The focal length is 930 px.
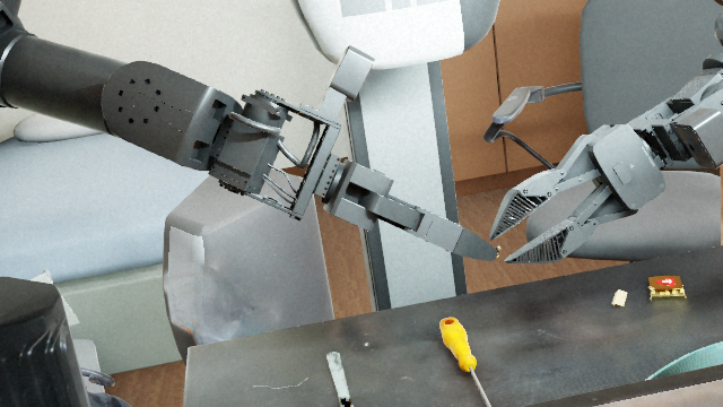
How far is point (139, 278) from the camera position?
2.550 m

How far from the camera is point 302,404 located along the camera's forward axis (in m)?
0.919

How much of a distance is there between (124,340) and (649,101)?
1532mm

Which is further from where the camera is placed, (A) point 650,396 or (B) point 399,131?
(B) point 399,131

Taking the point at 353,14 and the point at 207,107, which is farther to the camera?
the point at 353,14

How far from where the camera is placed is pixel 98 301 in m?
2.542

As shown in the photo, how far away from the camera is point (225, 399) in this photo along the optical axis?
0.948 metres

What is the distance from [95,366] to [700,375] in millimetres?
2049

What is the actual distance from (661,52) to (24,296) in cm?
146.1

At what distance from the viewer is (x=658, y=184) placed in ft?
3.000

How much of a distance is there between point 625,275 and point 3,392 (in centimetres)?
100.0

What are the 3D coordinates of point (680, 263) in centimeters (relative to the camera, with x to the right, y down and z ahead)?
(37.5, 7.1, 109.0)

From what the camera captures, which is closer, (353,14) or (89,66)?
(89,66)

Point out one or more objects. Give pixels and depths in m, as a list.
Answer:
- silver table knife (339,369): 0.967 m
- yellow screwdriver (460,348): 0.944 m

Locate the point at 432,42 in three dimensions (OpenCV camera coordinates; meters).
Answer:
(0.083, -0.189, 1.086)

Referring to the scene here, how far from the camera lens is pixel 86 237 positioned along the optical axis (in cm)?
251.4

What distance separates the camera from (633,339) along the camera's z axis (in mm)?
944

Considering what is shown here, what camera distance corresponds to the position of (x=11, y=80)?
3.006 ft
